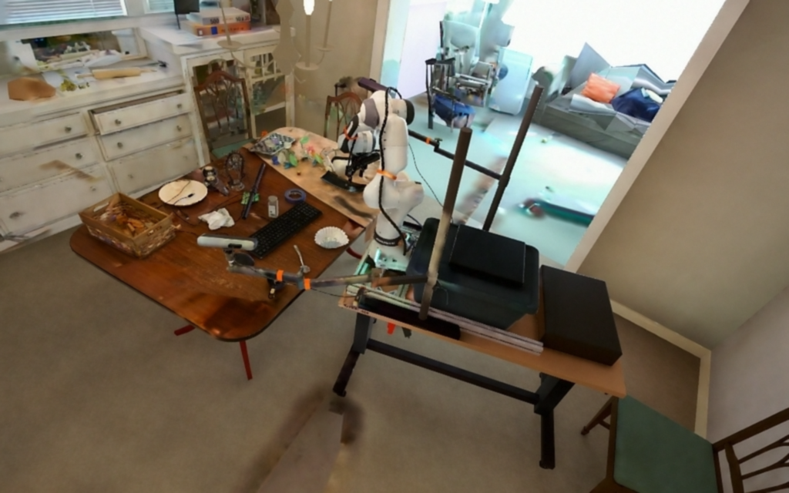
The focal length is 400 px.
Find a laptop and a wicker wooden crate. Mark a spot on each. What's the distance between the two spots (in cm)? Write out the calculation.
Laptop: at (471, 250), depth ~ 164.9 cm
Wicker wooden crate: at (119, 238), depth ~ 163.6 cm
Difference in the image plane ~ 145.9 cm
Depth difference = 164.9 - 163.6 = 1.3 cm
Straight-line distance = sqrt(difference in the image plane**2 + depth difference**2) = sqrt(145.9**2 + 1.3**2) = 145.9 cm
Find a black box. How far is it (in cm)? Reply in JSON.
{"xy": [586, 321], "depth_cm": 162.8}
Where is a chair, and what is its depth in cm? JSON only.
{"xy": [657, 440], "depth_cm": 176.5}
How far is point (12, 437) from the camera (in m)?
1.781
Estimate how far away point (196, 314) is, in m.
1.518
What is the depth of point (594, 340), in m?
1.556
